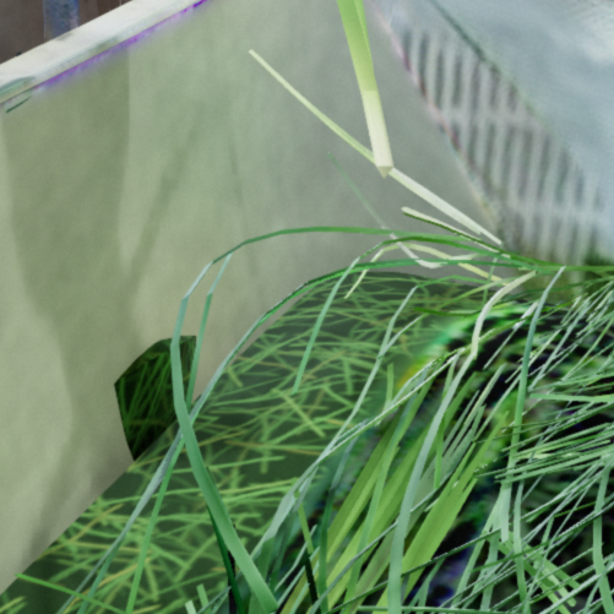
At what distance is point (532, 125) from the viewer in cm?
91.8

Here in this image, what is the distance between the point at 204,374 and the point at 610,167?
0.787ft

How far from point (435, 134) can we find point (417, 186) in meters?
0.072

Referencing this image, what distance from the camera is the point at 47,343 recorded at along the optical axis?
0.725 meters

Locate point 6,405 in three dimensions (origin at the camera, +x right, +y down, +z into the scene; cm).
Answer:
(-12.2, 4.0, 70.3)

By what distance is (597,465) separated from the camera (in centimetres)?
74.8

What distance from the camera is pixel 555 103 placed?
0.909m

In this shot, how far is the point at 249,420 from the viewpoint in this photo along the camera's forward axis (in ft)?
2.633

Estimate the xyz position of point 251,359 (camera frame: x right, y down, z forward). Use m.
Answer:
(-0.028, 0.026, 0.867)

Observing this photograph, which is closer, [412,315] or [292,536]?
[292,536]

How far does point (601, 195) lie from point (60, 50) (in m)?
0.333

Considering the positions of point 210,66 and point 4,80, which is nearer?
point 4,80

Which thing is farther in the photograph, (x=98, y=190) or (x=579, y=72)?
(x=579, y=72)

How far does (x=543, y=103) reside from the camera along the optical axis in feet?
2.991

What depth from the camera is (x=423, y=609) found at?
62.3cm

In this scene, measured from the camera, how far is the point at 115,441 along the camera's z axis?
80.2 cm

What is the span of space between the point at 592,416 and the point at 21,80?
0.320 m

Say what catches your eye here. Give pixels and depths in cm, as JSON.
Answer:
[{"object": "long green leaf", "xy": [347, 6], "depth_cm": 60.8}]
